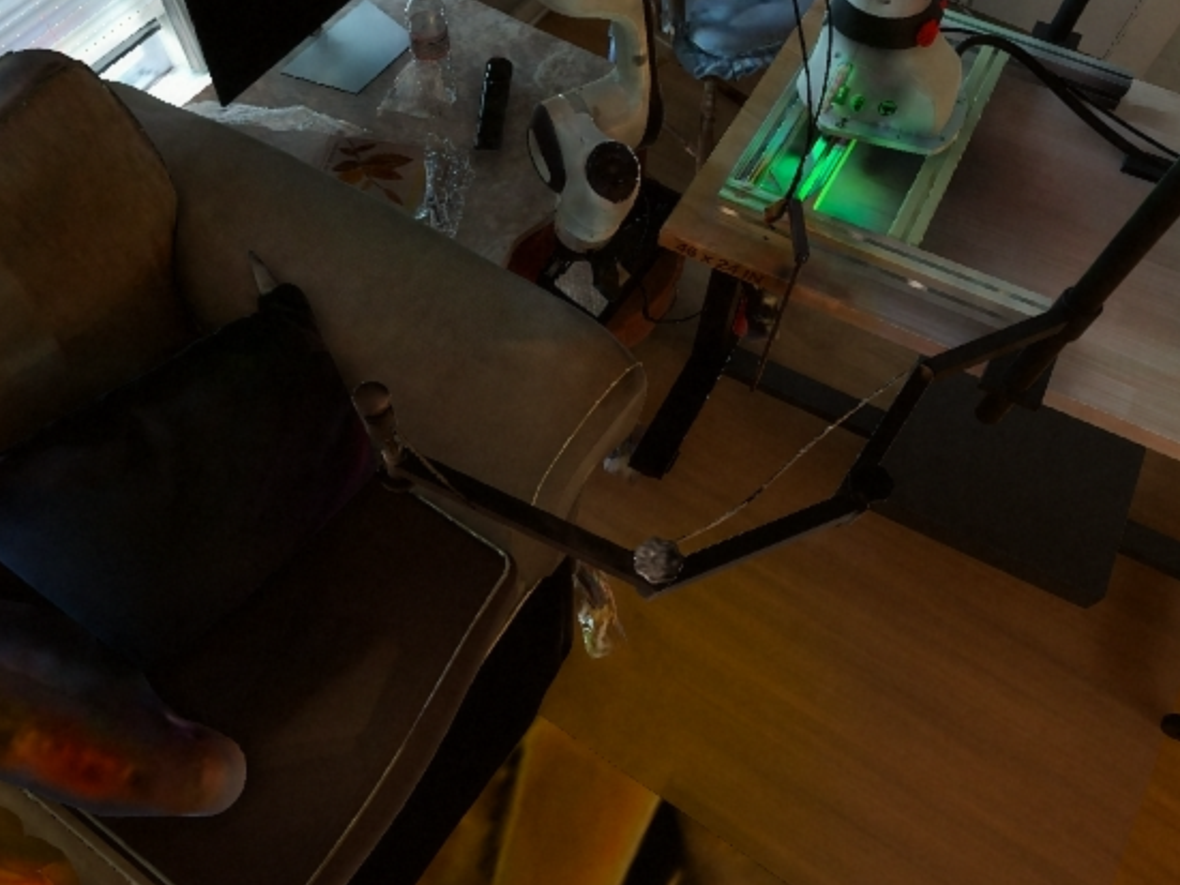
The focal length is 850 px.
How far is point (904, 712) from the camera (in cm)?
153.7
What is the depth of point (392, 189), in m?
1.340
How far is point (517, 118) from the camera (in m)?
1.420
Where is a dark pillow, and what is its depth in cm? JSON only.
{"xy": [170, 508], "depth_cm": 96.8}
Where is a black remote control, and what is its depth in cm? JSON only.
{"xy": [491, 93], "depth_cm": 140.3}
